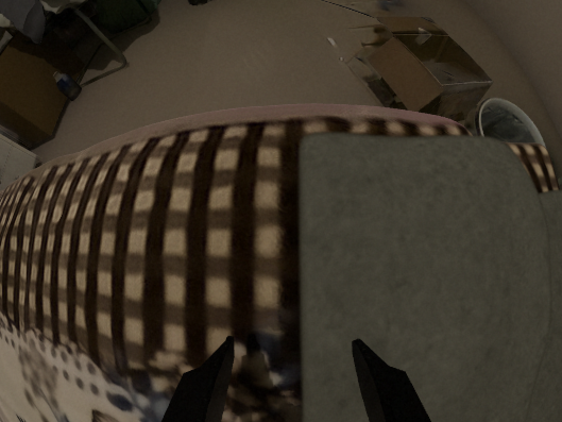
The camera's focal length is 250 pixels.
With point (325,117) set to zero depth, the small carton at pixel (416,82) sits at 38.5 cm.
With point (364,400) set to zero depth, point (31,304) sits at 7.0 cm.
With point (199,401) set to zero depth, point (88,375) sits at 6.3 cm.
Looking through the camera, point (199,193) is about 16.0 cm away.
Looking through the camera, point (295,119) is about 18.1 cm away.
